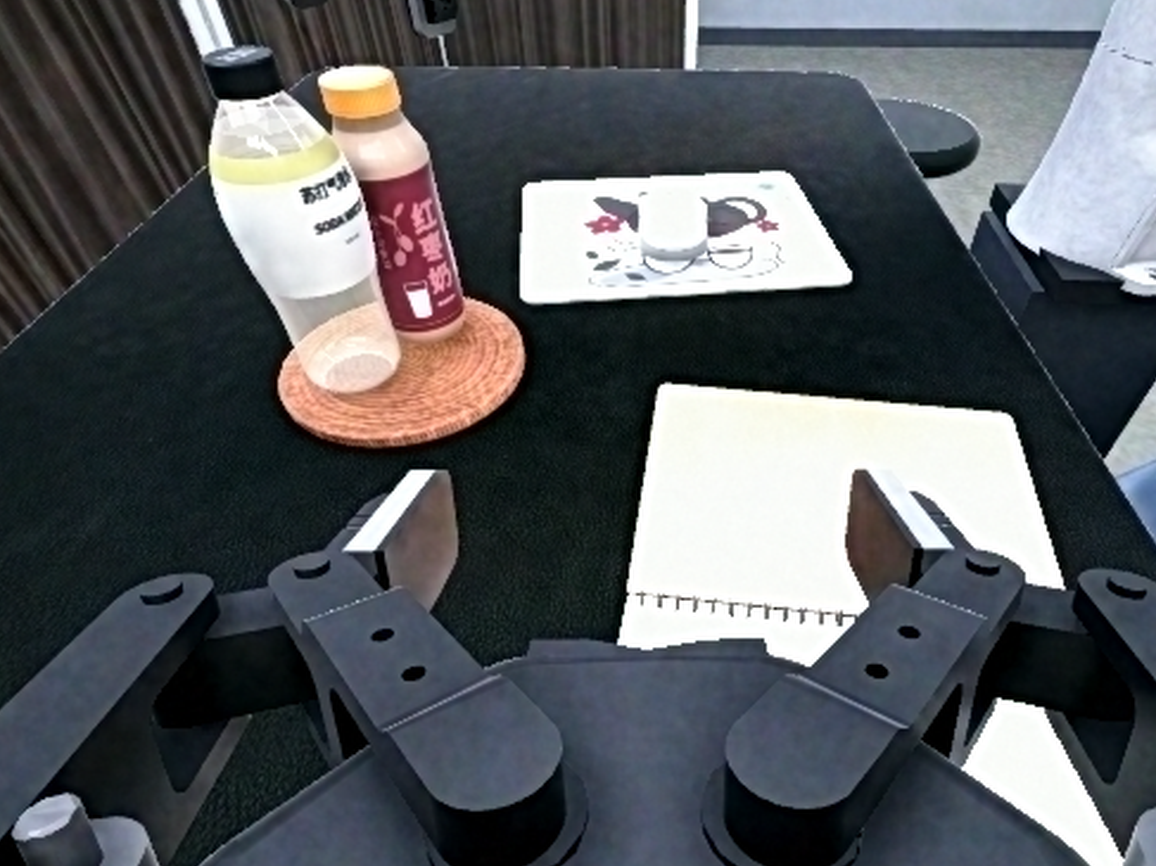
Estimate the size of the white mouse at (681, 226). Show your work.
Real size ≈ 5.5 cm
Edge pixels: (638, 226), (707, 226)
Apparent size = 707 - 638 = 69 px
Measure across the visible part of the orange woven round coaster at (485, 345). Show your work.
Real size ≈ 14.8 cm
Edge pixels: (292, 416), (521, 346)
Apparent size = sqrt((521 - 292)^2 + (416 - 346)^2) = 239 px
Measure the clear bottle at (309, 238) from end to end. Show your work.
Real size ≈ 15.9 cm
Edge pixels: (241, 102), (382, 382)
Apparent size = sqrt((382 - 241)^2 + (382 - 102)^2) = 313 px
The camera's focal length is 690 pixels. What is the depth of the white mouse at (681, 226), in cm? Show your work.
Distance = focal length * real size / apparent size = 690 * 5.5 / 69 = 55.0 cm
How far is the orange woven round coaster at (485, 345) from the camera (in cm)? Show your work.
Distance = focal length * real size / apparent size = 690 * 14.8 / 239 = 42.7 cm
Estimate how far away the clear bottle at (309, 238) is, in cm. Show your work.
Distance = focal length * real size / apparent size = 690 * 15.9 / 313 = 35.1 cm
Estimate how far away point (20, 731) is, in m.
0.073
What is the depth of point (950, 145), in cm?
129.4
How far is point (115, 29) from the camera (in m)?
0.881
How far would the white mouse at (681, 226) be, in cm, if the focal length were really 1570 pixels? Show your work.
Distance = focal length * real size / apparent size = 1570 * 5.5 / 69 = 125.1 cm
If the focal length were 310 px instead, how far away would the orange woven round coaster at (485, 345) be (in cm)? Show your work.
Distance = focal length * real size / apparent size = 310 * 14.8 / 239 = 19.2 cm
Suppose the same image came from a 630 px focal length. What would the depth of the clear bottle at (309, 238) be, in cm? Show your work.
Distance = focal length * real size / apparent size = 630 * 15.9 / 313 = 32.0 cm
